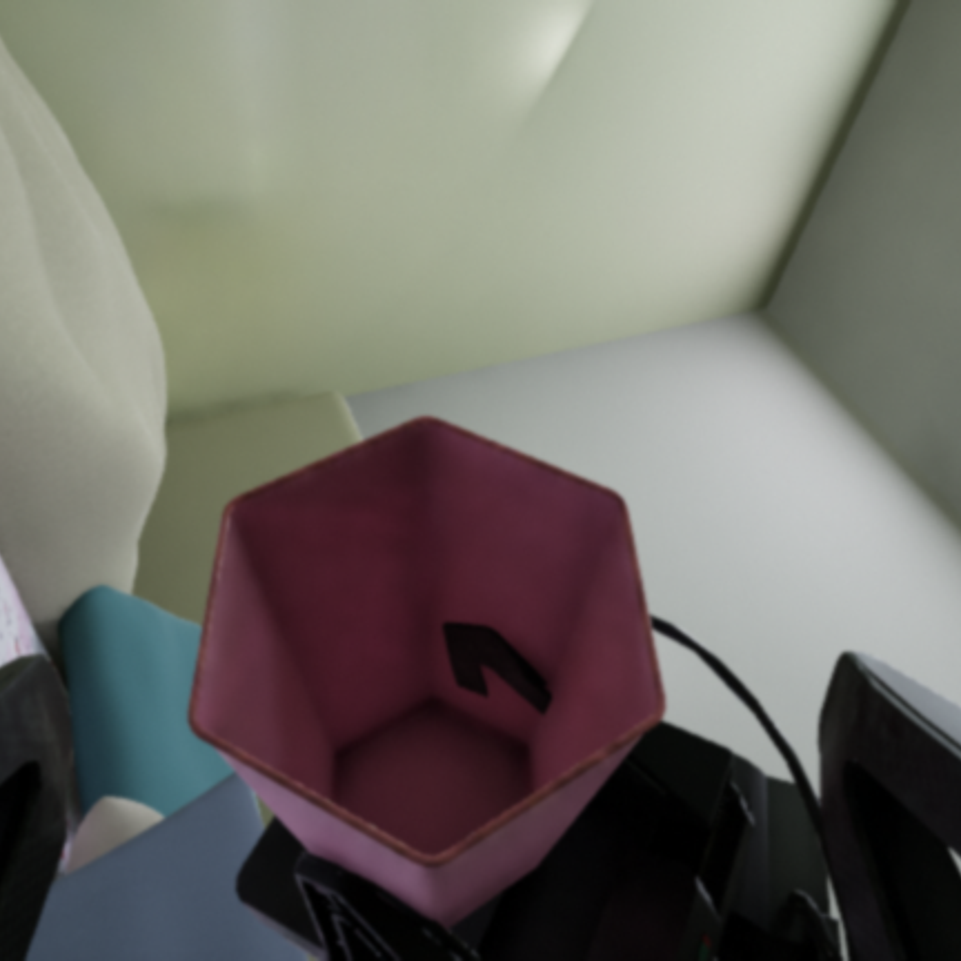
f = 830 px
Prompt: how far forward along the tool axis is the pink hexagonal cup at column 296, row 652 relative to the finger tips
Measure in m. Roughly is fine.
Response: 0.06 m

Prompt: Quick one: is the pink hexagonal cup leftward of the tool tip?
Response: Yes

Prompt: How much should the hand move up or down, in its own frame, to line up with the spot at column 345, row 795? Measure in m. Roughly is fine.
Response: Down: 0.09 m

